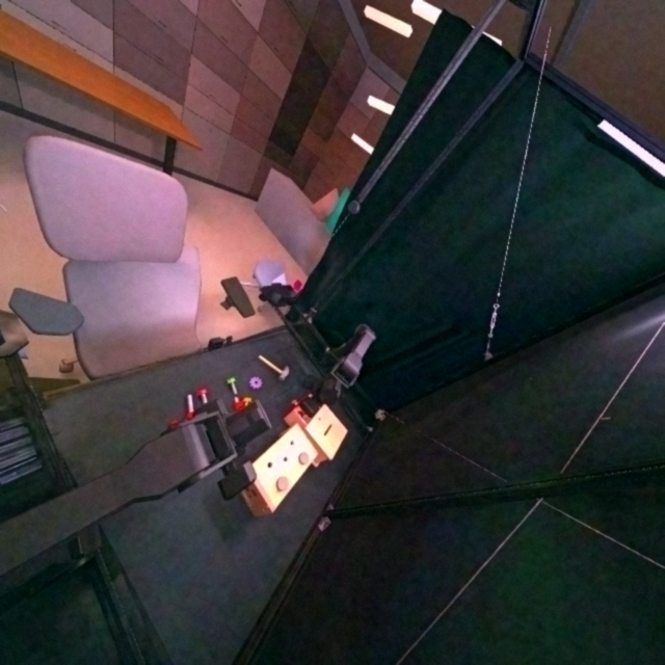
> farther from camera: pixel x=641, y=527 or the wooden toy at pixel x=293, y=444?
wooden toy at pixel x=293, y=444
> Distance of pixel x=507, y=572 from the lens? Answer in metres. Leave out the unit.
0.29
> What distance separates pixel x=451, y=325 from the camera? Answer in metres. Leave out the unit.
0.88
